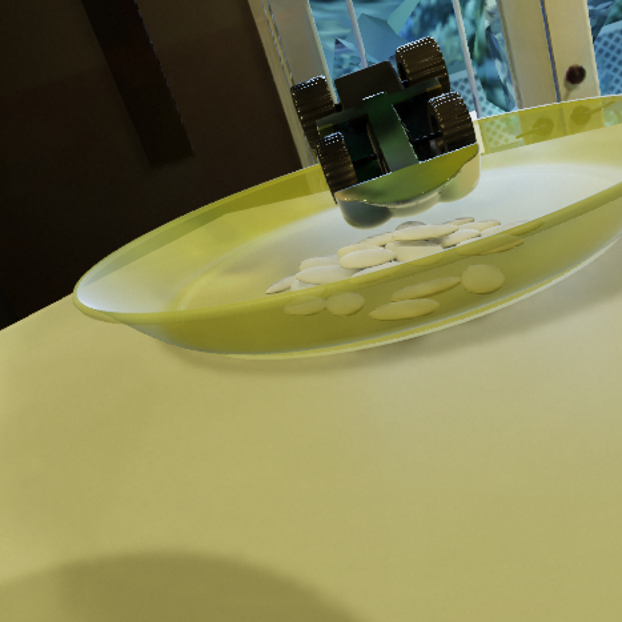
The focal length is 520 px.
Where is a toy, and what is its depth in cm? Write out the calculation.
Position in the image: (388, 129)
Endpoints: (319, 163), (467, 109)
Size in the image = √((467 - 319)² + (163 - 109)²) = 158 px
Physical size ≈ 5.1 cm
Depth = focal length × physical size / size in the image = 520 × 5.1 / 158 = 16.8 cm
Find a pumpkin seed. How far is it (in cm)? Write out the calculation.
Position in the image: (410, 233)
Endpoints: (391, 236), (459, 228)
Size in the image = √((459 - 391)² + (236 - 228)²) = 68 px
Physical size ≈ 1.8 cm
Depth = focal length × physical size / size in the image = 520 × 1.8 / 68 = 13.8 cm
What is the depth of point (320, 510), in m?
0.067
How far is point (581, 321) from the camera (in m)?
0.092
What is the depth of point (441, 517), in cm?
6.1
